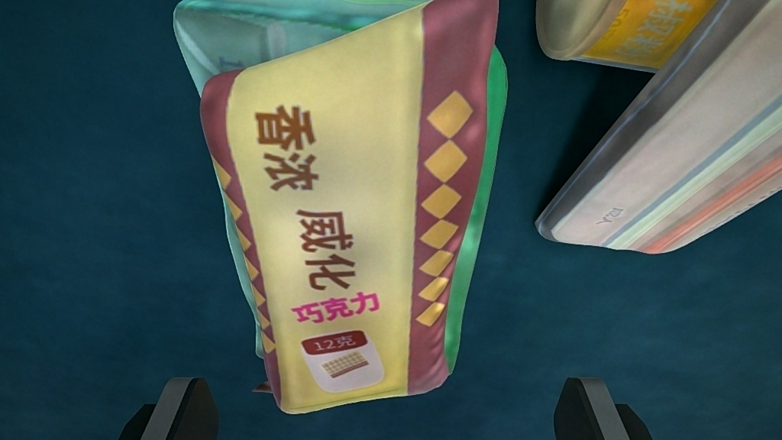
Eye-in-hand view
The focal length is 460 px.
| pixel 514,83 fingertip range (inches) | 4.4 |
| sideways alignment to pixel 428,274 (inches; positive means right) | 0.5 |
| required lateral move for pixel 315,118 | left |
| fingertip approach offset of pixel 428,274 (inches) | 0.9 |
